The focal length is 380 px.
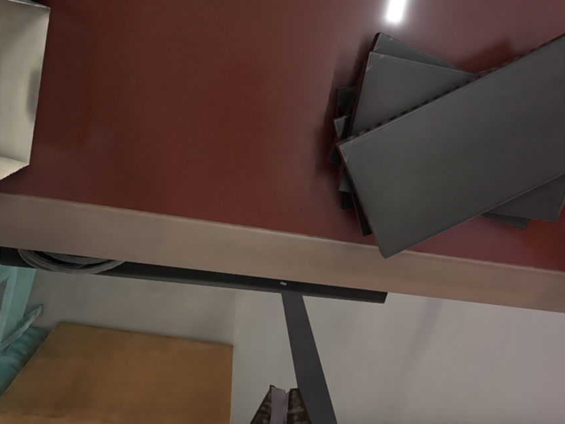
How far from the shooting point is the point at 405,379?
1372mm

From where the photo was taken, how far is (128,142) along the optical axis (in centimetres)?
26.2

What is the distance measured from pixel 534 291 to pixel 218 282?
0.303 m

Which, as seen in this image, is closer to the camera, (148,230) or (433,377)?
(148,230)

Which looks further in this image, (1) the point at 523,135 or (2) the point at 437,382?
(2) the point at 437,382

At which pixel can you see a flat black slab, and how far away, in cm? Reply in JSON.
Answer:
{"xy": [479, 158], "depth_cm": 24.2}

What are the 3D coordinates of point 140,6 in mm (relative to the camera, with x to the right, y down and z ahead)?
(-88, -127, 238)

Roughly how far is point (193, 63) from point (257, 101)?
0.048m

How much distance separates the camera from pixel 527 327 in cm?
135.3

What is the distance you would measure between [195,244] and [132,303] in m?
0.995

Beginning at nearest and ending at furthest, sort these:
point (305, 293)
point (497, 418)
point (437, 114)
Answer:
point (437, 114) → point (305, 293) → point (497, 418)

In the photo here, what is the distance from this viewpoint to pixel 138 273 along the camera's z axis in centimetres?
38.9

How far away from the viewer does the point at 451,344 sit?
134.1 centimetres

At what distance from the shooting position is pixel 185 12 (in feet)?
0.790

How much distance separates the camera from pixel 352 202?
0.285 meters

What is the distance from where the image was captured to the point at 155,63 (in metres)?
0.249

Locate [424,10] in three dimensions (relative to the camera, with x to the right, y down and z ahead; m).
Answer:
(0.096, -0.137, 0.253)

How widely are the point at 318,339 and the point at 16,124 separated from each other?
117.5cm
